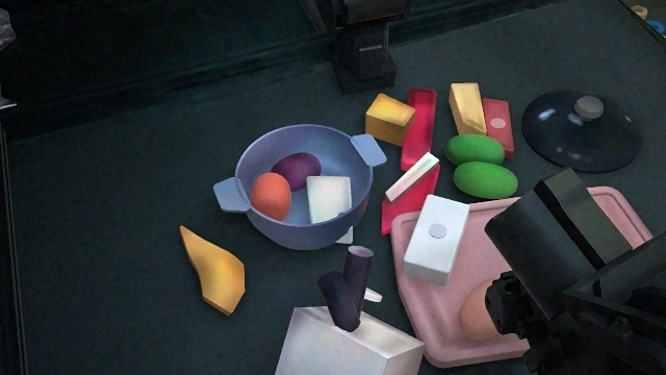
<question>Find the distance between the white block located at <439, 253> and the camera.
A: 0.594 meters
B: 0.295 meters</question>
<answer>A: 0.594 meters</answer>
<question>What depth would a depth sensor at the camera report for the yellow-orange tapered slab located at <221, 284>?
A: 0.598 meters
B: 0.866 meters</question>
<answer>A: 0.598 meters</answer>
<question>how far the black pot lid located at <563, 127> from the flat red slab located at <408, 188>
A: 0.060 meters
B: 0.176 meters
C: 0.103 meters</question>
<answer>B: 0.176 meters</answer>
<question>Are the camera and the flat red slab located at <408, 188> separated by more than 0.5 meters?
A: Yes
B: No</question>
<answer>A: Yes</answer>
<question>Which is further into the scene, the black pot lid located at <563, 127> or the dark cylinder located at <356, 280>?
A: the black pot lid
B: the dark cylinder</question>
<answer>A: the black pot lid</answer>
